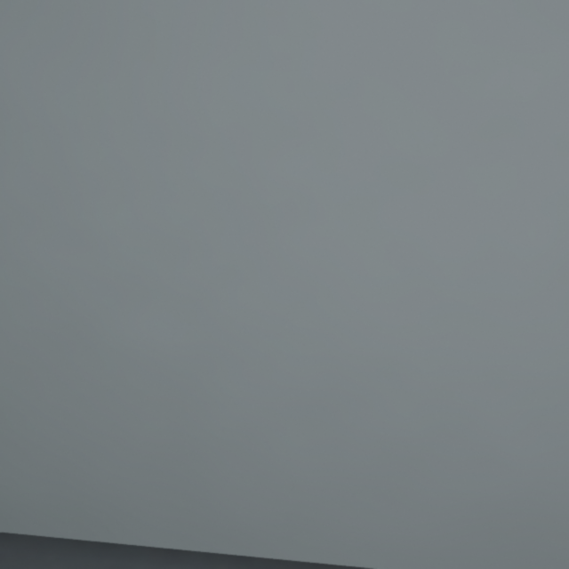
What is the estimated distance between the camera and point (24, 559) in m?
4.27

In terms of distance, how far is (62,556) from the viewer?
14.042ft

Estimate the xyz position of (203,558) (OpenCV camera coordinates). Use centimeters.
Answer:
(-15.2, 51.3, 428.3)

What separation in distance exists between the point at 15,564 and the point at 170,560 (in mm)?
288

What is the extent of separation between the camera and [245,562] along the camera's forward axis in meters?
4.28

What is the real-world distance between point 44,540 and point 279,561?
17.54 inches

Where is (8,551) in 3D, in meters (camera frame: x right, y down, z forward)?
(-0.516, 0.500, 4.286)

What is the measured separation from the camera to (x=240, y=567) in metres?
4.27

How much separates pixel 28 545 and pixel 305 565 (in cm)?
52.2

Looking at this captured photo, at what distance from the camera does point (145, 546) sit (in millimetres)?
4304

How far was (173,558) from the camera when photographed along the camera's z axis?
4281 millimetres

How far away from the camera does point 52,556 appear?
4.28 meters

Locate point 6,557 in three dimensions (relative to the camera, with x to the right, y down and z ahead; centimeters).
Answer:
(-51.8, 51.0, 427.3)

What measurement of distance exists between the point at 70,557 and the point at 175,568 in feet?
0.65

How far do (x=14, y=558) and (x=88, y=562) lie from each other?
13.8 centimetres

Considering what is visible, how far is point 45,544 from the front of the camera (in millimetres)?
4302

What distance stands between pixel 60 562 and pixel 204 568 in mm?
269

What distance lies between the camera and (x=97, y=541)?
4310 mm
